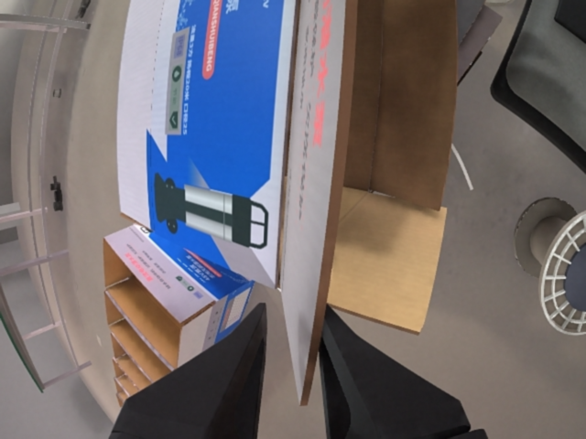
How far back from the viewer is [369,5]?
30.6 centimetres

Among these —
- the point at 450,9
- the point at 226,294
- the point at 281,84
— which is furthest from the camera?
the point at 226,294

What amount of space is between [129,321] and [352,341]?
0.907m

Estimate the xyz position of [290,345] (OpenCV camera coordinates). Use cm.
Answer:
(-0.1, 7.1, 14.5)

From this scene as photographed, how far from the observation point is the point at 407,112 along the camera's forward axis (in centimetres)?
31.0

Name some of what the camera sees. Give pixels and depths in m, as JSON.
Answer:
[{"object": "open cardboard box", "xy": [128, 370], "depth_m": 0.940}]

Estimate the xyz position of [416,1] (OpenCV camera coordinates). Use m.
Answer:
(0.160, -0.283, 0.257)

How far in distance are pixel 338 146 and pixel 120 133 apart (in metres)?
0.351

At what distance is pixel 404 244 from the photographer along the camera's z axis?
254 millimetres

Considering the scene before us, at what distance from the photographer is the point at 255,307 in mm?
102

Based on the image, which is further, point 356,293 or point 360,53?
point 360,53

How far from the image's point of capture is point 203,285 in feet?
2.237

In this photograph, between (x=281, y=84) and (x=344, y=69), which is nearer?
(x=344, y=69)

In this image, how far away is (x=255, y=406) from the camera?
0.082 m

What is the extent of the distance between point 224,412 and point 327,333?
0.048 meters

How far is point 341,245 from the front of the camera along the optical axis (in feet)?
0.853

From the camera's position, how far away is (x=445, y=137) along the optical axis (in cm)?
27.5

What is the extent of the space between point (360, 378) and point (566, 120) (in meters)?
0.469
